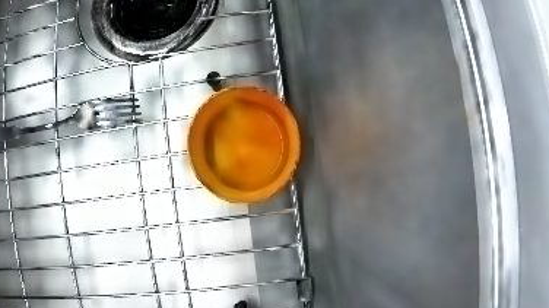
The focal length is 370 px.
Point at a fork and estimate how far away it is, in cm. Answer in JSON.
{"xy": [86, 118], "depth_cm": 27.5}
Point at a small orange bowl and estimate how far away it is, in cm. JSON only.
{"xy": [260, 133], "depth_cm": 27.4}
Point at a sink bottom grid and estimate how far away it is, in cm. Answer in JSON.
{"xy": [305, 291], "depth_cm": 27.3}
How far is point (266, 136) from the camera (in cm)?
27.4
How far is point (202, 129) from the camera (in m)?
0.260
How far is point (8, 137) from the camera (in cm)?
27.0
